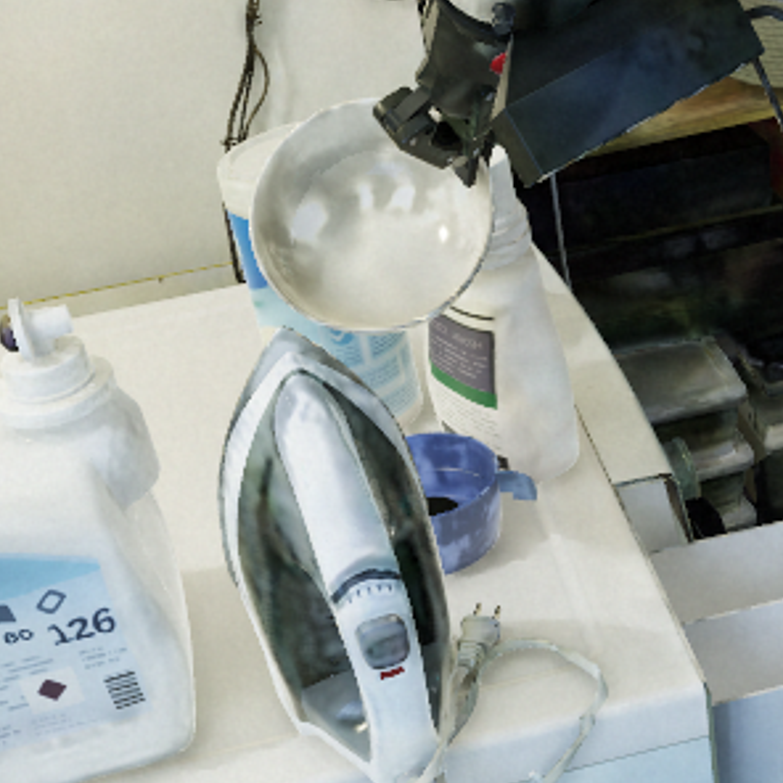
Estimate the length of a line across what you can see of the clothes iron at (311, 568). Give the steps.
Real span: about 11.4 cm
Opposite edges: (235, 586), (436, 539)
Span in pixels = sqrt((436 - 235)^2 + (586 - 539)^2) = 206 px
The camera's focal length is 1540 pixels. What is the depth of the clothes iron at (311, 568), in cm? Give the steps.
Depth = focal length * real span / span in pixels = 1540 * 11.4 / 206 = 85.2 cm
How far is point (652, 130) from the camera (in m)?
1.796
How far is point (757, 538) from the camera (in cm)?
108.3
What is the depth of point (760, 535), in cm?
108.3
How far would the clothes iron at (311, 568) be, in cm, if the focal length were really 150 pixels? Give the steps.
Depth = focal length * real span / span in pixels = 150 * 11.4 / 206 = 8.3 cm
